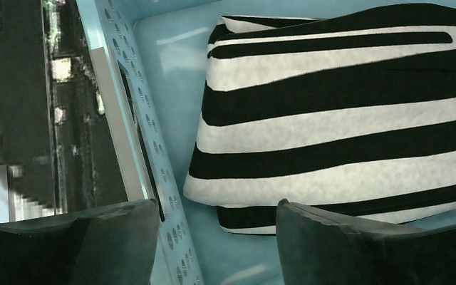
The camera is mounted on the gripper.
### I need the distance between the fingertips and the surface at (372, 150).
Roughly 14.3 centimetres

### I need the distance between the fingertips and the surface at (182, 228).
Roughly 11.4 centimetres

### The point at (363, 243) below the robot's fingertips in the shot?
Yes

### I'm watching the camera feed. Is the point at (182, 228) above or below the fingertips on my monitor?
Below

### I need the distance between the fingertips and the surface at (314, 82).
Roughly 12.3 centimetres

